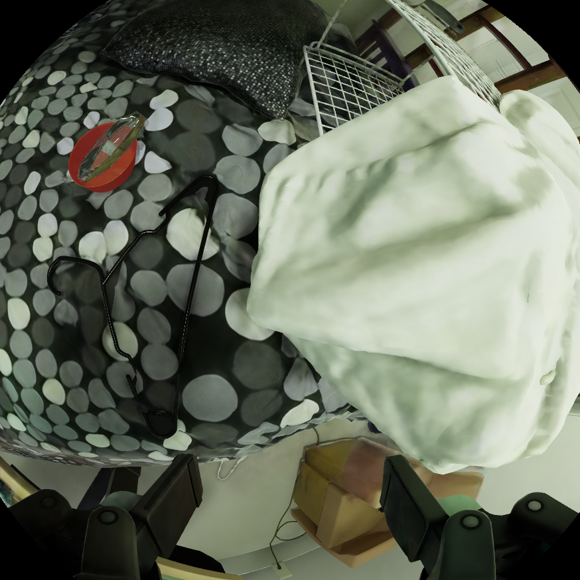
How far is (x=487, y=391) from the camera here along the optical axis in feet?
0.277

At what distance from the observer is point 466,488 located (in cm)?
66.6

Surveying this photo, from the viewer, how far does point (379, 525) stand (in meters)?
0.874

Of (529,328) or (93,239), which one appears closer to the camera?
(529,328)

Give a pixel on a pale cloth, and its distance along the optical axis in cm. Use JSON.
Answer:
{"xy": [428, 263], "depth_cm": 8.7}

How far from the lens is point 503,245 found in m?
0.069

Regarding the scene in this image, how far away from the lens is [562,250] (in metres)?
0.063

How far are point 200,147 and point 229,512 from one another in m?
1.652

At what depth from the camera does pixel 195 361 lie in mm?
316

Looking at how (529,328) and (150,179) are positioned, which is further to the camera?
(150,179)

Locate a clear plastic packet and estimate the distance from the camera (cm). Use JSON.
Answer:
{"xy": [99, 156], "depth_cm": 24.6}

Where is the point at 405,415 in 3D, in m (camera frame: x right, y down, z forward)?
(0.071, 0.077, 0.125)

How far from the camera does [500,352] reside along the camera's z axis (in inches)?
2.95

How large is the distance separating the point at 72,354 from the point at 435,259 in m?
0.412

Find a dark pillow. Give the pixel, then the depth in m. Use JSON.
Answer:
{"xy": [220, 40], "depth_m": 0.268}

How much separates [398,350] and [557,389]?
0.115 m

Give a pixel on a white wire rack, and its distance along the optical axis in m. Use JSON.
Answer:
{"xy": [315, 101], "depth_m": 0.284}

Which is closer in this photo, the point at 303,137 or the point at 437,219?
the point at 437,219

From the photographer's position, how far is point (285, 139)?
1.293ft

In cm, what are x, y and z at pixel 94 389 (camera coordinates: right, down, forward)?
(-28.4, 13.9, 25.1)

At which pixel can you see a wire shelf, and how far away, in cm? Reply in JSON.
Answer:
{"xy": [448, 72], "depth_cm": 9.6}

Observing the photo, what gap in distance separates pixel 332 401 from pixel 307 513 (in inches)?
45.24

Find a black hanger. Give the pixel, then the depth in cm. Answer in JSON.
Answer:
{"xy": [107, 290], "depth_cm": 26.9}
